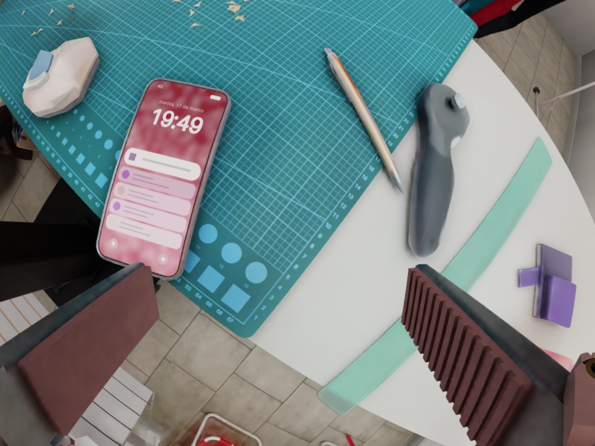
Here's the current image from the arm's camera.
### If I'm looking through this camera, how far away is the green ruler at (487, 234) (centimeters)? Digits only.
25.5

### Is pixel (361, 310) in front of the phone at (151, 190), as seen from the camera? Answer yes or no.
no

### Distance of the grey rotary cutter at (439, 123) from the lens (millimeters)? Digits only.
225

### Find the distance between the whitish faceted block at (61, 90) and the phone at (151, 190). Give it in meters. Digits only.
0.123

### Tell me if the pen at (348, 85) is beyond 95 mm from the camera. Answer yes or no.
yes

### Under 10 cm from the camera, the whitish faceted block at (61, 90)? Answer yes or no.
no

